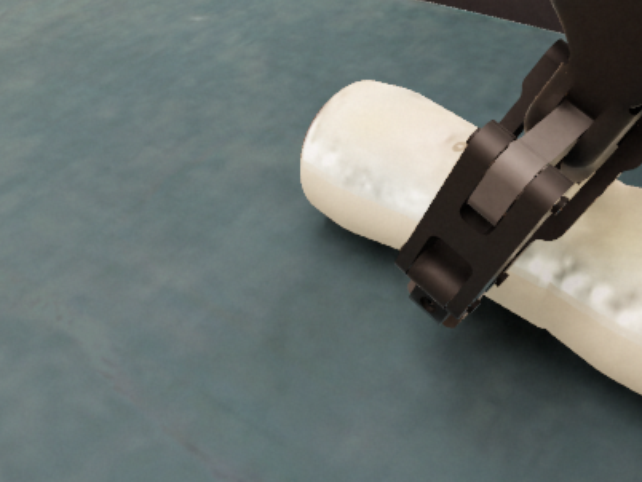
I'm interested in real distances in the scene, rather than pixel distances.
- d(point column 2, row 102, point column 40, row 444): 255 millimetres
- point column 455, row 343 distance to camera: 290 millimetres
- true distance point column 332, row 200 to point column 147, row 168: 129 millimetres
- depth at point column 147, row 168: 388 millimetres
